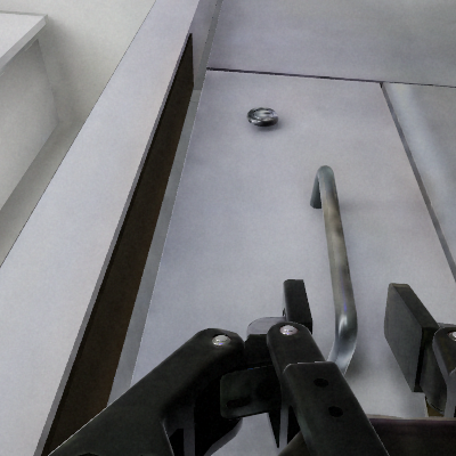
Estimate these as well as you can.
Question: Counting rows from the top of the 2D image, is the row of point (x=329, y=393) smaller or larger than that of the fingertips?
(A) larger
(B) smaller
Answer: (A) larger

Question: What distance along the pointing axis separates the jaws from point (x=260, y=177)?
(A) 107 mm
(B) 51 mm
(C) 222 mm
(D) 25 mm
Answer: (A) 107 mm

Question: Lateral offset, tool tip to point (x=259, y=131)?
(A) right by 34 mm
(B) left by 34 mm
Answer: (B) left by 34 mm

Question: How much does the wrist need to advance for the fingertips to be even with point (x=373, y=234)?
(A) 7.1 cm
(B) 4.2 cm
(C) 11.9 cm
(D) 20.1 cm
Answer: (A) 7.1 cm

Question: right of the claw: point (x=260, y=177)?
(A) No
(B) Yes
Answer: (A) No

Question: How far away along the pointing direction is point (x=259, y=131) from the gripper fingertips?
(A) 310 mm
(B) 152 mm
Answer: (B) 152 mm

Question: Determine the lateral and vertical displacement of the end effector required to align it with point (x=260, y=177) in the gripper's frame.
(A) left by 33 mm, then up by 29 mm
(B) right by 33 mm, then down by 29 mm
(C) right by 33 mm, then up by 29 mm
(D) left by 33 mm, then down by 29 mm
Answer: (A) left by 33 mm, then up by 29 mm

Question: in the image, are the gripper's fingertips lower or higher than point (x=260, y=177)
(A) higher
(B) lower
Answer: (B) lower

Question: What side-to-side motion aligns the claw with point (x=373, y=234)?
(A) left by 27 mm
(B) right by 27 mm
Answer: (B) right by 27 mm

